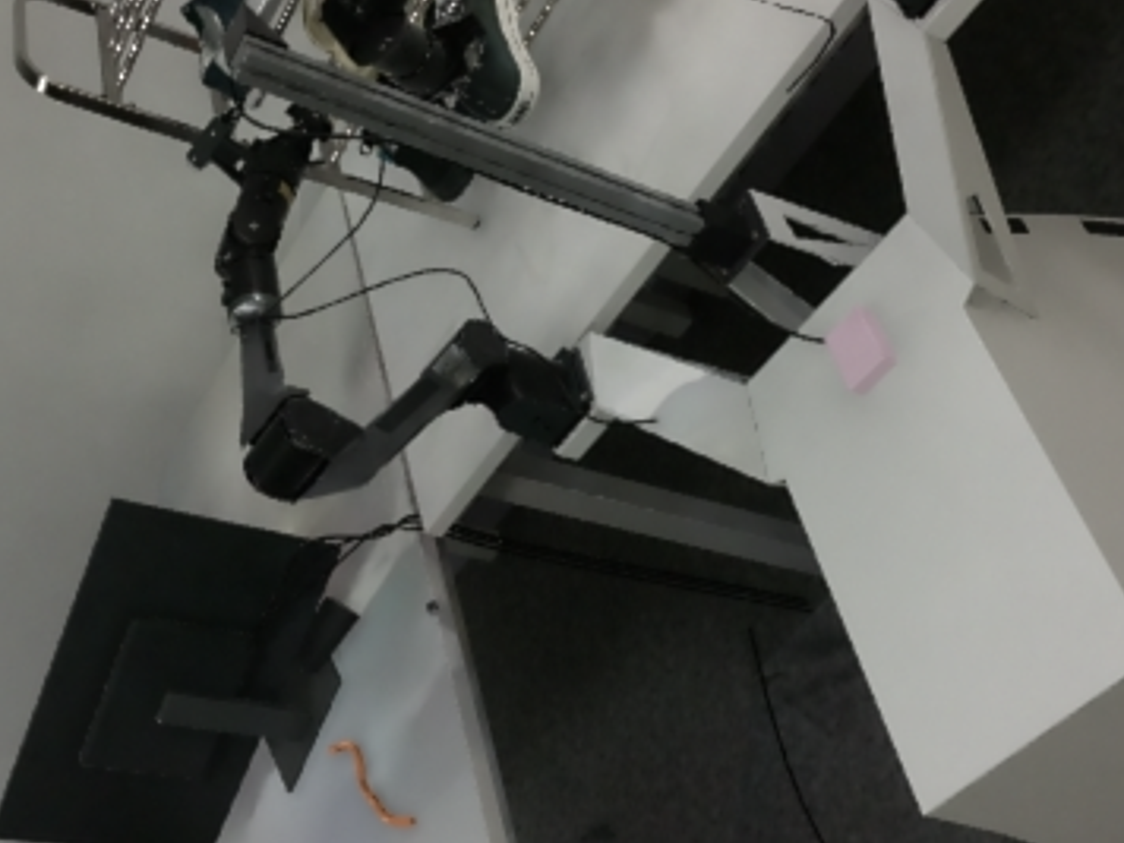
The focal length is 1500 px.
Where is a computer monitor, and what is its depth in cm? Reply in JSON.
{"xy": [172, 620], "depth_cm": 198.9}
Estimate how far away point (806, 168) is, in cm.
259.9
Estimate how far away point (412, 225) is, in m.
2.166
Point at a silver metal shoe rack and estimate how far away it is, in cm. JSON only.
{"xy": [112, 39], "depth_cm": 183.1}
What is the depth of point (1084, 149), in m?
2.092
